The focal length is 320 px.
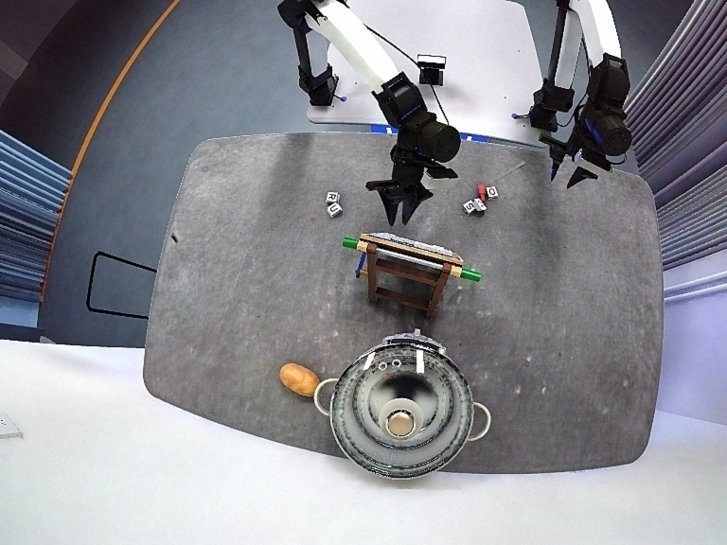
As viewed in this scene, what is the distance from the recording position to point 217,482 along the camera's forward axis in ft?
1.28

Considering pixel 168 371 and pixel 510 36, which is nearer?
pixel 168 371

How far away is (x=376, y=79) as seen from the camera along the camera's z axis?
424mm

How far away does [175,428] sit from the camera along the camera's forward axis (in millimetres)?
549

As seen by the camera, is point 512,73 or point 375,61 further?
point 512,73

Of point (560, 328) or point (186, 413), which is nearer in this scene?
point (560, 328)

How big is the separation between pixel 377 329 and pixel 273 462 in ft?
1.14

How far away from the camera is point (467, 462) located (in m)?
0.56

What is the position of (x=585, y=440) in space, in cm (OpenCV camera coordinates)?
(50.6, 38.3, 52.1)

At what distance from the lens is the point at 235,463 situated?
47.7 centimetres

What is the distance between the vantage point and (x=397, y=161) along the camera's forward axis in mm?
525

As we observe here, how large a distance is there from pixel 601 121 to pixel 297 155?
2.231 feet

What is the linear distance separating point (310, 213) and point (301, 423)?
0.48m

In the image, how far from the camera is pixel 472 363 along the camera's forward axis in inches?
23.69

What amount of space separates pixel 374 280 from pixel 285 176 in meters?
0.38

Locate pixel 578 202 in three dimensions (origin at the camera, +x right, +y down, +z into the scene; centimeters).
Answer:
(52.5, -17.0, 63.2)

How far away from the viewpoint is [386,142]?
0.73 metres

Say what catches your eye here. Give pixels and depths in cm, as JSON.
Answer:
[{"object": "green electric pot", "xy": [431, 343], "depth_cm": 51.0}, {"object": "panel", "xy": [443, 254], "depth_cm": 50.6}, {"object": "orange brown potato", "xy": [294, 380], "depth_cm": 58.8}]
